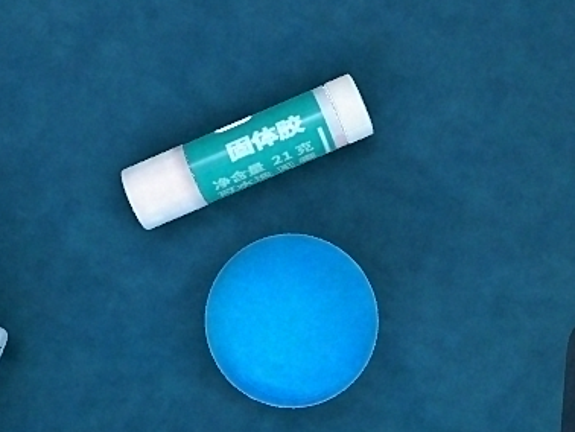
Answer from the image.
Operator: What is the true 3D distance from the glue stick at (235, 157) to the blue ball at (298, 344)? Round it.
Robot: 8 cm
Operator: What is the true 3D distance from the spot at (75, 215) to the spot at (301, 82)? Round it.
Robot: 10 cm
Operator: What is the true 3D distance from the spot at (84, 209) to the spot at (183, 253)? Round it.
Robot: 4 cm
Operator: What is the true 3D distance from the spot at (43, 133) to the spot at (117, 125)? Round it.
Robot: 3 cm
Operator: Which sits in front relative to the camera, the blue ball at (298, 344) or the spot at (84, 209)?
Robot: the blue ball at (298, 344)
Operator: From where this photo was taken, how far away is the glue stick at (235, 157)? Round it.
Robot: 38 cm
